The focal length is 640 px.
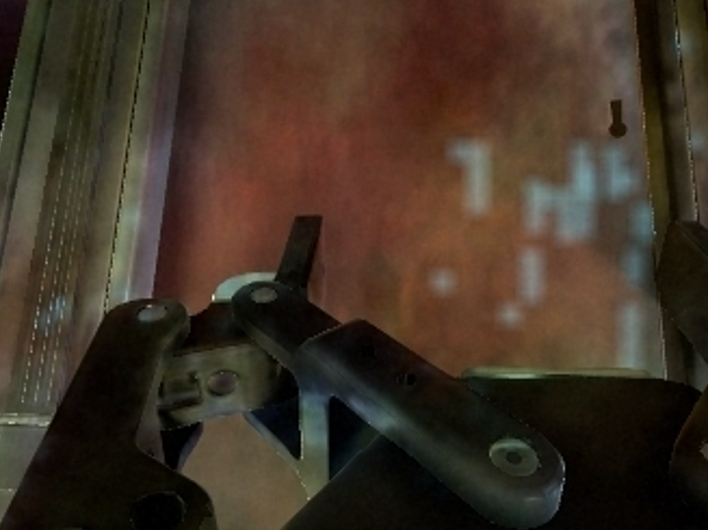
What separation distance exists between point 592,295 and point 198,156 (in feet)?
0.422

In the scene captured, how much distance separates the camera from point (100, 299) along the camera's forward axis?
0.629 ft

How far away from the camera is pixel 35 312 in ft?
0.631

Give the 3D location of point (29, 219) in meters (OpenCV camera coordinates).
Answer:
(-0.099, -0.014, 0.202)

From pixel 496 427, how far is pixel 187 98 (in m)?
0.172

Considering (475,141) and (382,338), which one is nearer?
(382,338)

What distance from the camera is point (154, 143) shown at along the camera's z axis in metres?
0.201

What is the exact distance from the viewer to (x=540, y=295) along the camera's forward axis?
0.167m

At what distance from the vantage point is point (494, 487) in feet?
0.234

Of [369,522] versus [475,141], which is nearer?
[369,522]

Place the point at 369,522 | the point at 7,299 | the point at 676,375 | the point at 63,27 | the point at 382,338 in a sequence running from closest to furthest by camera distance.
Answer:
1. the point at 369,522
2. the point at 382,338
3. the point at 676,375
4. the point at 7,299
5. the point at 63,27

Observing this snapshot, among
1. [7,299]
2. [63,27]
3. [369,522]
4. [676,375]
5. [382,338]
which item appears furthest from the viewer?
[63,27]

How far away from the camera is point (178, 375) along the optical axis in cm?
11.2

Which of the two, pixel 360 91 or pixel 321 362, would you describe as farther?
pixel 360 91

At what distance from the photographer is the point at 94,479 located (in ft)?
0.258

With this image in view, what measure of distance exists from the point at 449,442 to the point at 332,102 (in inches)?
5.62

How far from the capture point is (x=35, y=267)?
0.640 feet

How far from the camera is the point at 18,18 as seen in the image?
12.74 inches

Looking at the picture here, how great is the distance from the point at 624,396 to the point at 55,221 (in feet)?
0.557

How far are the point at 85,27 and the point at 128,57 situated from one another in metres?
0.019

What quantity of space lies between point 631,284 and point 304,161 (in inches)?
3.98

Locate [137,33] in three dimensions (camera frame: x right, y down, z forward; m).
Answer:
(-0.071, -0.076, 0.212)

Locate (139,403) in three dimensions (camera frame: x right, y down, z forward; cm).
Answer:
(-3.0, 1.9, 9.1)
